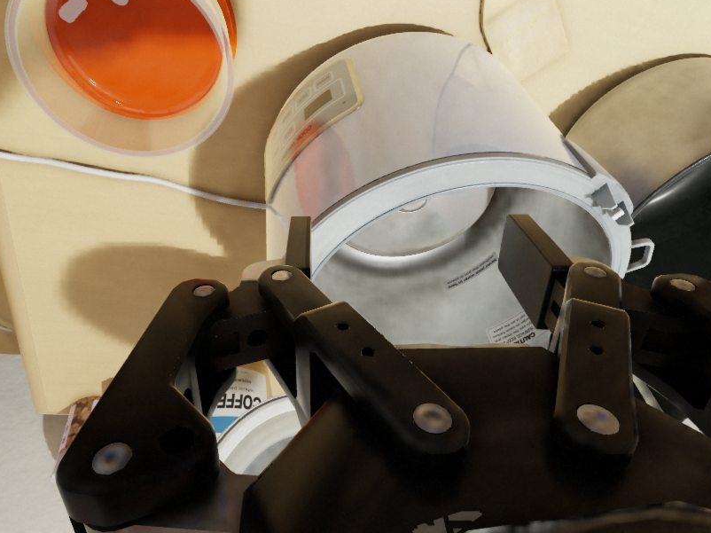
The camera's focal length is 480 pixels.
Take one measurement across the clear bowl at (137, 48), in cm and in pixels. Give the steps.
Physical span: about 15.1 cm
Edge pixels: (9, 62), (233, 62)
Apparent span = 233 - 9 = 224 px
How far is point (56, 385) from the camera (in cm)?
73.6
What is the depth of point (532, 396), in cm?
8.7
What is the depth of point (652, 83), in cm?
44.2
